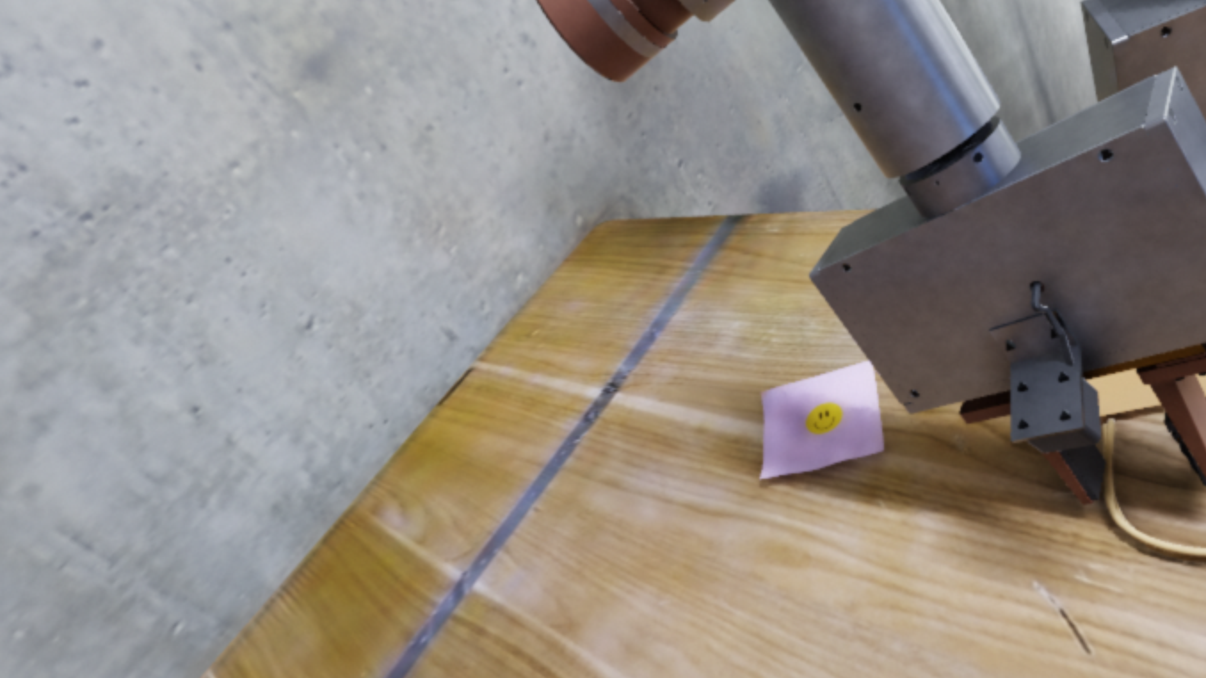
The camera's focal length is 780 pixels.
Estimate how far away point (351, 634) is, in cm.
58.7
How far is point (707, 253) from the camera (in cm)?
70.3
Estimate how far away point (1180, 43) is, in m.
0.310
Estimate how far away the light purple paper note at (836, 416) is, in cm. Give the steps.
Physical span ≈ 7.6 cm
Edge pixels: (763, 436), (878, 405)
Span in pixels = √((878 - 763)² + (436 - 405)²) = 119 px
Distance = focal length × physical span / span in pixels = 780 × 7.6 / 119 = 49.8 cm
